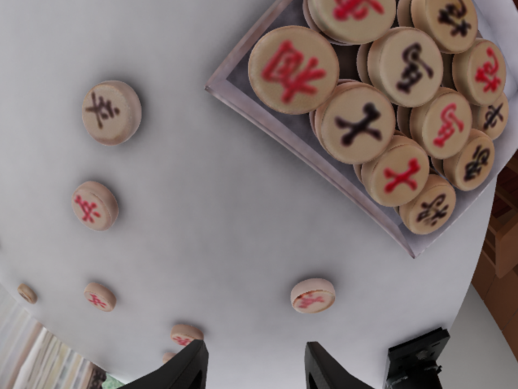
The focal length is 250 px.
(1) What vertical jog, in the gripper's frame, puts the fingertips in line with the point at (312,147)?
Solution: Up 9.1 centimeters
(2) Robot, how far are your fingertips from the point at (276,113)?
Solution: 10.4 centimeters
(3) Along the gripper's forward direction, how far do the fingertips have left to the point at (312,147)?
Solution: 1.3 centimeters
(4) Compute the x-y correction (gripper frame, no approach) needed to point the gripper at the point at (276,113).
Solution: Right 0.9 centimeters, up 10.3 centimeters
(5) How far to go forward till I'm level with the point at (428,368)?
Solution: 7.6 centimeters
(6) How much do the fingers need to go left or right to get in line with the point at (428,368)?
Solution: Right 19.7 centimeters
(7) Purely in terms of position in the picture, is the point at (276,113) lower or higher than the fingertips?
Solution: Higher
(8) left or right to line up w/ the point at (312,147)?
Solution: Right
